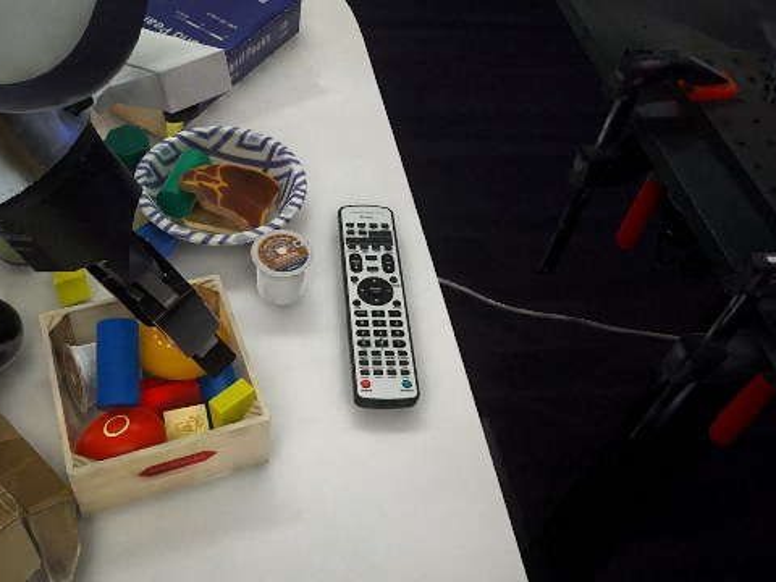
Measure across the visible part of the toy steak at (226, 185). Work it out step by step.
True size ≈ 7.2 cm
Edges: (196, 168), (268, 210)
Apparent size = √((268 − 196)² + (210 − 168)²) = 83 px
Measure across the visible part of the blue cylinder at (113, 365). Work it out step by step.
True size ≈ 3.0 cm
Edges: (95, 365), (140, 365)
Apparent size = 140 − 95 = 45 px
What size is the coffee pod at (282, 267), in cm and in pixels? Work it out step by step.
True size ≈ 6.1 cm
Edges: (282, 229), (282, 303)
Apparent size = 303 − 229 = 74 px
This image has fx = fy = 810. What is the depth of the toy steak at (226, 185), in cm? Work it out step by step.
Depth = focal length × true size ÷ apparent size = 810 × 7.2 ÷ 83 = 70.3 cm
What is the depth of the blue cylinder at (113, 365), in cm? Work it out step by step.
Depth = focal length × true size ÷ apparent size = 810 × 3.0 ÷ 45 = 54.0 cm
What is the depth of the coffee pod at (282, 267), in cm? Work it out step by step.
Depth = focal length × true size ÷ apparent size = 810 × 6.1 ÷ 74 = 66.8 cm
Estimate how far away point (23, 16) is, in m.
0.240
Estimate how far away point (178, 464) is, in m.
0.536
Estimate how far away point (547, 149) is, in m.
2.020
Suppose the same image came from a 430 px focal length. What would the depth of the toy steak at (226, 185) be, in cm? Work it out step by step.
Depth = focal length × true size ÷ apparent size = 430 × 7.2 ÷ 83 = 37.3 cm
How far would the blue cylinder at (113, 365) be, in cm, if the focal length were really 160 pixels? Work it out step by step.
Depth = focal length × true size ÷ apparent size = 160 × 3.0 ÷ 45 = 10.7 cm
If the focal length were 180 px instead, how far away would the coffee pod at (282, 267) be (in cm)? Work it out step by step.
Depth = focal length × true size ÷ apparent size = 180 × 6.1 ÷ 74 = 14.8 cm
